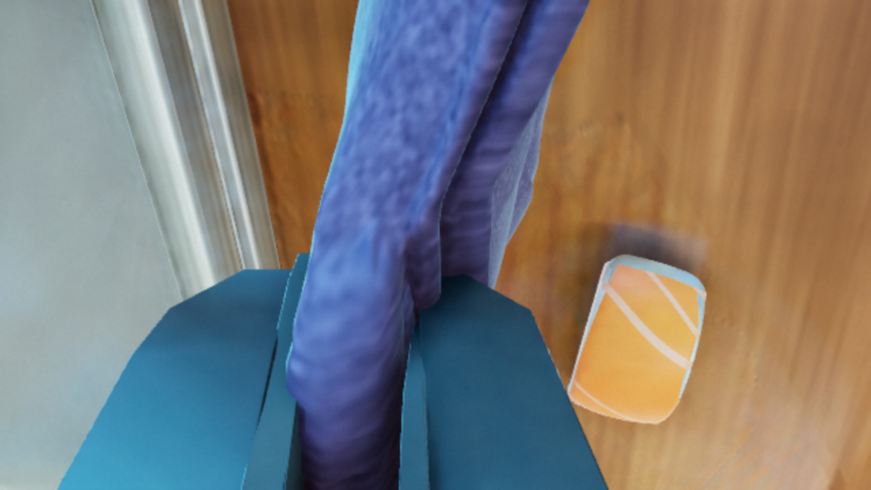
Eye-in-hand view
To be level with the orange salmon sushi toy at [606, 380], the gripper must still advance 9 cm.
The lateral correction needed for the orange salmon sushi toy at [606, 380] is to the right.
